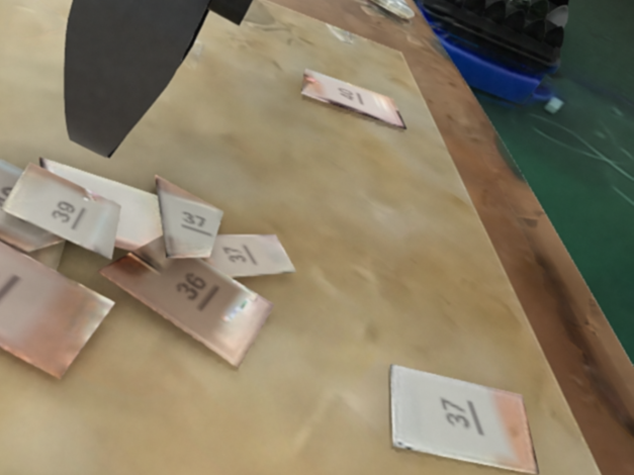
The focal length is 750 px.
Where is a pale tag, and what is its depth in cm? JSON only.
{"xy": [46, 205], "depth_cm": 23.1}
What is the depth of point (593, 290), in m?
1.968
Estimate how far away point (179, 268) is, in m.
0.241
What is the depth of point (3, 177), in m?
0.244
